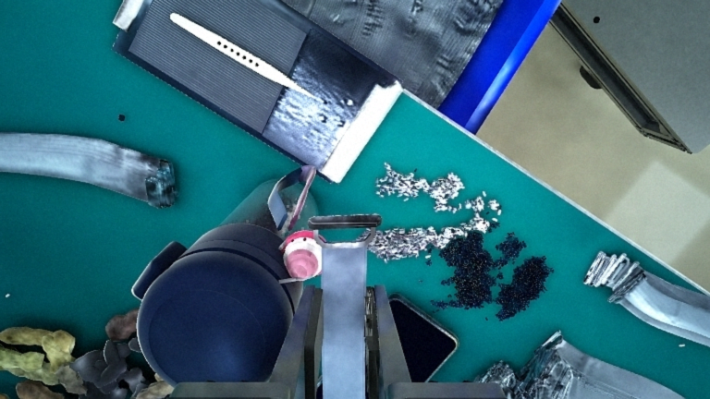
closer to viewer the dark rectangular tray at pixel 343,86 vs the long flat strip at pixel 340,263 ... the long flat strip
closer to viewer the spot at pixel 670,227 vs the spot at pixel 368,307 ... the spot at pixel 368,307
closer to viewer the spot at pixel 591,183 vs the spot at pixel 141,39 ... the spot at pixel 141,39
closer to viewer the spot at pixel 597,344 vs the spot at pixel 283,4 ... the spot at pixel 283,4
